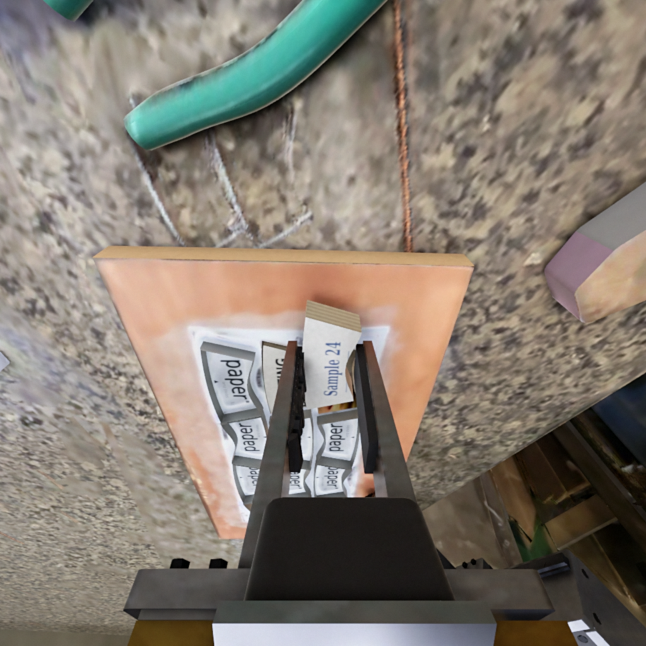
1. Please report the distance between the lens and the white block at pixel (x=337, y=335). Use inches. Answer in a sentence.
The range from the camera to the white block at pixel (x=337, y=335) is 4.8 in.
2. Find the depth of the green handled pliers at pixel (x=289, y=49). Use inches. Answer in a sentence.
Relative to the camera, the green handled pliers at pixel (x=289, y=49) sits at a depth of 3.4 in.
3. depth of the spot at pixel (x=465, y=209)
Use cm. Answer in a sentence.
From the viewpoint of this photo, the spot at pixel (x=465, y=209) is 12.8 cm away.
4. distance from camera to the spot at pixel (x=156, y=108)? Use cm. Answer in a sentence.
From the lens, the spot at pixel (x=156, y=108) is about 9.4 cm away.
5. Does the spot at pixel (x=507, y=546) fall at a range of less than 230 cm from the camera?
yes
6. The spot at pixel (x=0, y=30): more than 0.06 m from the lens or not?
yes
